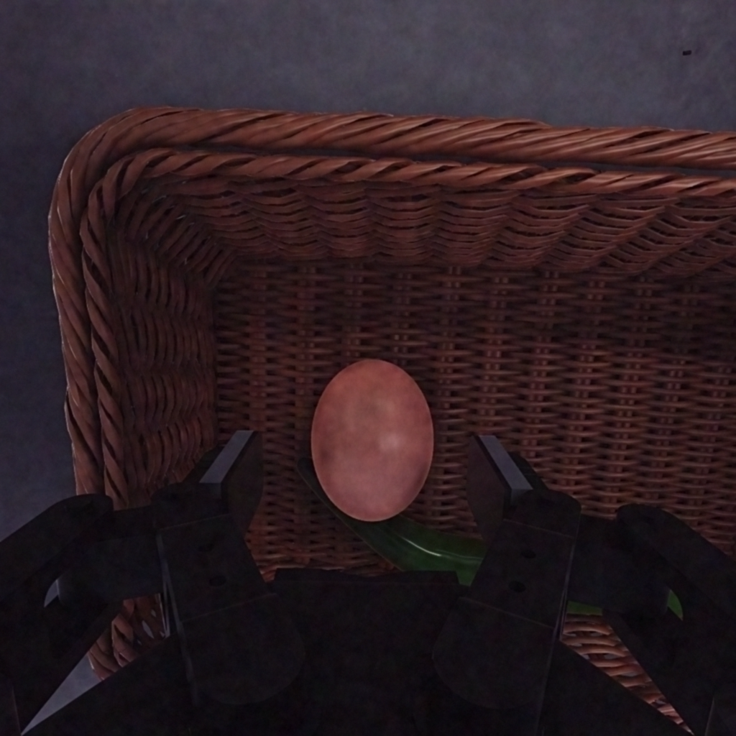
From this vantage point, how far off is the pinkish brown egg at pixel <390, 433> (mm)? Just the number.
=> 157
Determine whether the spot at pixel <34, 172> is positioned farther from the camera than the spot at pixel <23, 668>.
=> yes
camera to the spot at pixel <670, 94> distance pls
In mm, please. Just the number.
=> 184
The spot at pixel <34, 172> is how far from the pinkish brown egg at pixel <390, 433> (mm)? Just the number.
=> 169
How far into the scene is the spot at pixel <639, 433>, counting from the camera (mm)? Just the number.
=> 202
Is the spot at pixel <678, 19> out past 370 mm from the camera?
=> no
